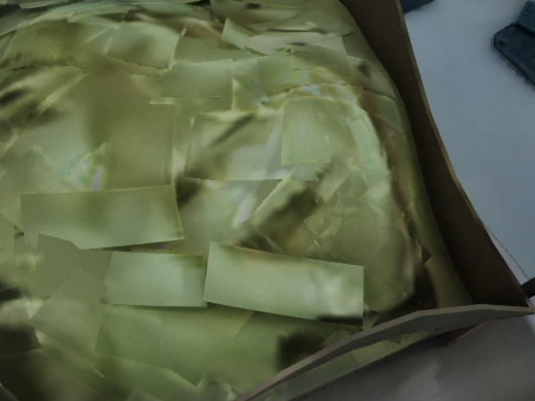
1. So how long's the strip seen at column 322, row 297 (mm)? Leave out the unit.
45
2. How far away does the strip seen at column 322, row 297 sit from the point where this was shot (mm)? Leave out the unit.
173
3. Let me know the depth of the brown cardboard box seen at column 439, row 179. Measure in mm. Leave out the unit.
206
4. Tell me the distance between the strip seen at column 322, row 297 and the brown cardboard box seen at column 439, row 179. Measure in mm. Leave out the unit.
68
